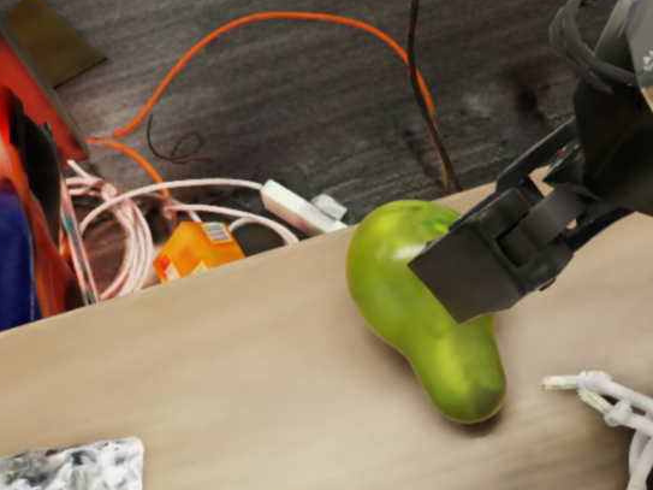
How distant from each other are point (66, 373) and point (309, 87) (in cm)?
133.6

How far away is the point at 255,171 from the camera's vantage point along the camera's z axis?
182.2cm

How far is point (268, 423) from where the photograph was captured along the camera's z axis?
546mm

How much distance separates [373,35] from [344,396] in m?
1.402

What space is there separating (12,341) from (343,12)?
1.407 meters

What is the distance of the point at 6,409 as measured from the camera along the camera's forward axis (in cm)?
56.9

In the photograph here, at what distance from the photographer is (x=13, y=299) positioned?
1.378 meters

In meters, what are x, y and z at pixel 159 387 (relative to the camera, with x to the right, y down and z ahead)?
(-0.078, 0.066, 0.562)

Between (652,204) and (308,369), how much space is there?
0.251 m

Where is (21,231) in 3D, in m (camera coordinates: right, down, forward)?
(-0.360, -0.016, 1.430)

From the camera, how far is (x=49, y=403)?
567mm

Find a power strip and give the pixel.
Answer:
(314, 212)

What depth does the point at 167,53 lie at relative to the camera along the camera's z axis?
1.935 metres

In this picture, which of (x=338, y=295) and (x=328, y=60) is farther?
(x=328, y=60)

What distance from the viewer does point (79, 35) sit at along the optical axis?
1977 mm

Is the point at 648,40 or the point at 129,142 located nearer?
the point at 648,40

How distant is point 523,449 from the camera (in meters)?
0.524

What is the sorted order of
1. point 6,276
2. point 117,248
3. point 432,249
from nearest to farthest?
point 432,249 < point 6,276 < point 117,248
